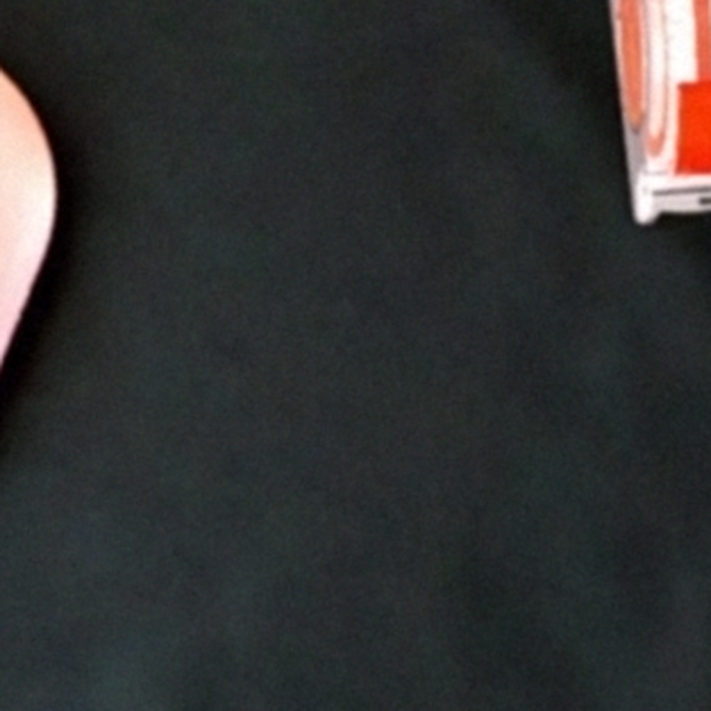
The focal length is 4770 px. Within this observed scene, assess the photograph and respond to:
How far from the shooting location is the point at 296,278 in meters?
1.10

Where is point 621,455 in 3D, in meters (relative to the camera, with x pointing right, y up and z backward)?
(0.060, -0.023, -1.084)

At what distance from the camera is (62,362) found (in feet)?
3.60

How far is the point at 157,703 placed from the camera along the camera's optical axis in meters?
1.07

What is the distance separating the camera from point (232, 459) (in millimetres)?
1088

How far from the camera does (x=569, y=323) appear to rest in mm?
1095

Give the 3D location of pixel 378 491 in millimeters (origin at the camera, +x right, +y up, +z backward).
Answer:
(5, -31, -1083)

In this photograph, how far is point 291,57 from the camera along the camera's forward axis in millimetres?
1122

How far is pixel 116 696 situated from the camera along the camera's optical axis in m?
1.07

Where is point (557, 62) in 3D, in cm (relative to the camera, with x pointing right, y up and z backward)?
(4.7, 6.9, -111.6)

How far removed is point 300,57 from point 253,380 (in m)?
0.08

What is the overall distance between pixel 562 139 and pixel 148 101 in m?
0.10

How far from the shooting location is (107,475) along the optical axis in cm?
108.8

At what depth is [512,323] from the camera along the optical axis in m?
1.09

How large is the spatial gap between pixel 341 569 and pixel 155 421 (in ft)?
0.18
